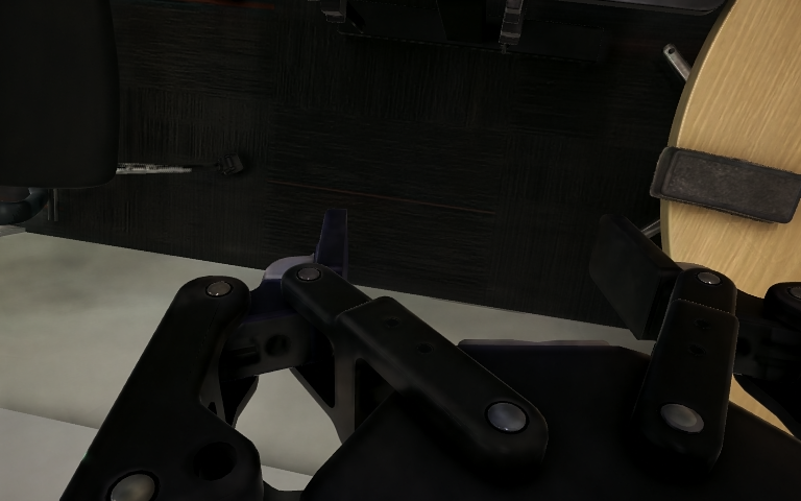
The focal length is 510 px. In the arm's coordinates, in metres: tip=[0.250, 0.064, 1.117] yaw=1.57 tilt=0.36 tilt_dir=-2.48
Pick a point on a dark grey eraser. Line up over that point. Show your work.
Dark grey eraser: pixel (681, 174)
Spot straight below the gripper: (487, 157)
Error right in the picture ≈ 0.193 m
Error up in the picture ≈ 0.002 m
Picture right, in the arm's axes = (cos(yaw), sin(yaw)) = (cos(1.57), sin(1.57)) = (0.001, 1.000)
Picture up, in the arm's axes = (-sin(yaw), cos(yaw)) = (-1.000, 0.001)
Move = error right × picture right + error up × picture up = 0.193 × (0.001, 1.000) + 0.002 × (-1.000, 0.001) = (-0.002, 0.193) m
Target = tip + move = (0.250, 0.064) + (-0.002, 0.193) = (0.248, 0.257) m
Distance to move = √((-0.002)² + 0.193²) = 0.193 m
Lined up before the move (within 0.02 m)? 0.193 ≥ 0.02, so no
